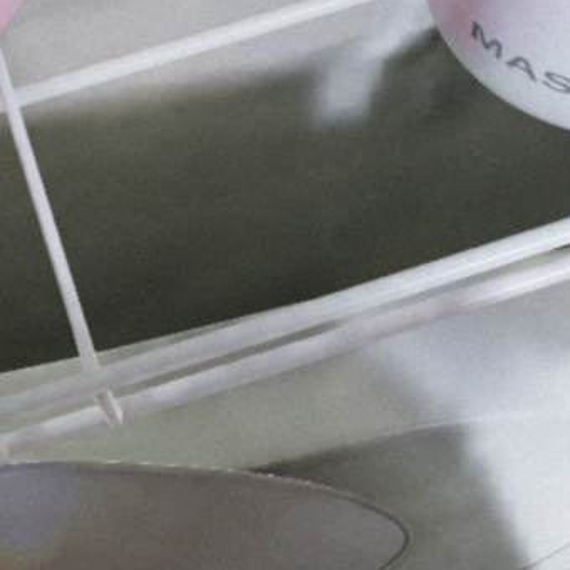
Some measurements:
The surface at (321, 500) sits 0.539 m from the camera.
From the look of it, the surface at (507, 46) is 0.327 m from the camera.
Out of the surface at (418, 435) and the surface at (376, 158), closest to the camera is the surface at (418, 435).
The photo places the surface at (393, 170) at a depth of 1.145 m.
The z-distance from the camera to the surface at (351, 560) is 0.564 m.
The vector from the surface at (376, 158) to the surface at (507, 46) has a length of 0.791 m.
Along the camera's viewing axis, the surface at (309, 176) is 1.107 m out.
The surface at (309, 176) and the surface at (321, 500) sit about 0.589 m from each other.
